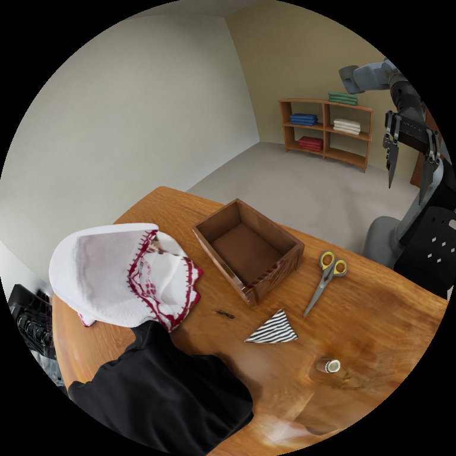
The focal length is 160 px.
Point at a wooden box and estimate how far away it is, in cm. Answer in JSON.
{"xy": [265, 252], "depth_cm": 34.9}
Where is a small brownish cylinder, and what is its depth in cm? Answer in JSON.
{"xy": [326, 365], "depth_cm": 13.2}
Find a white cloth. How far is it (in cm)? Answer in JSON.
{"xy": [159, 272], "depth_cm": 37.8}
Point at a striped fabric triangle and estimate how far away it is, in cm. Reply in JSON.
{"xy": [268, 331], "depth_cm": 23.5}
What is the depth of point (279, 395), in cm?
14.9
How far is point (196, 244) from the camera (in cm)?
42.6
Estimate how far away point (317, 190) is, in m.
1.519
